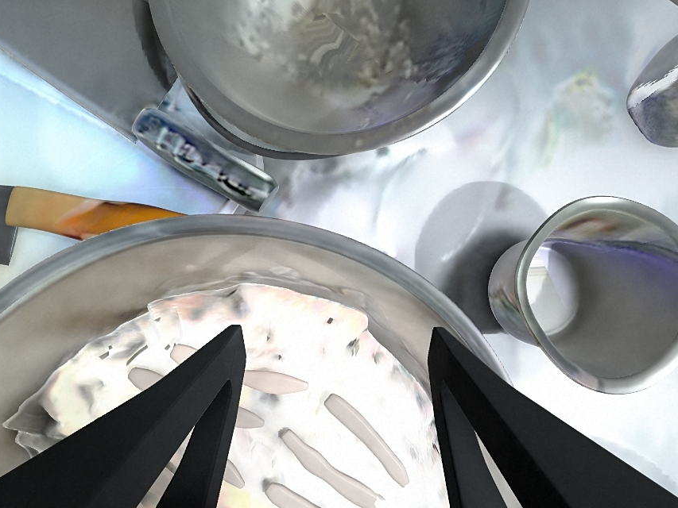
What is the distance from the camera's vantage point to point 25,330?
0.738 ft

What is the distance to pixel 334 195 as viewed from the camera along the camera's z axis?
330 mm

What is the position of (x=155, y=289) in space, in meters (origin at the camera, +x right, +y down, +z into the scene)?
(-0.123, 0.024, 0.264)

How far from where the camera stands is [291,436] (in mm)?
256

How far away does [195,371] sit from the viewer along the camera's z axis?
80 mm

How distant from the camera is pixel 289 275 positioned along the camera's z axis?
10.62 inches

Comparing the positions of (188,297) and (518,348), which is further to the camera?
(518,348)

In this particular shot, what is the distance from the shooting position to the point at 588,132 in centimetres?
33.1

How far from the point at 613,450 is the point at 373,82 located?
37.8 centimetres

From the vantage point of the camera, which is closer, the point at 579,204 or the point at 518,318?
the point at 579,204

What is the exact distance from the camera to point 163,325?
0.257 metres

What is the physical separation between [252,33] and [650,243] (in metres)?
0.339

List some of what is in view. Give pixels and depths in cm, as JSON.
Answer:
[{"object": "long wavy pale strip", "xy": [308, 461], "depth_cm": 25.7}, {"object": "small steel cup", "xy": [574, 292], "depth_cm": 32.4}, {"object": "pale curved strip", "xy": [346, 416], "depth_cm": 25.8}]

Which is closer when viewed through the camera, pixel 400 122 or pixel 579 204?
pixel 400 122

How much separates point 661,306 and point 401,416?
19.7cm

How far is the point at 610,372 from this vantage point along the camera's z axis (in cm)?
24.6

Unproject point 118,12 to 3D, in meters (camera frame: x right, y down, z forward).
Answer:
(-0.167, -0.185, 0.301)
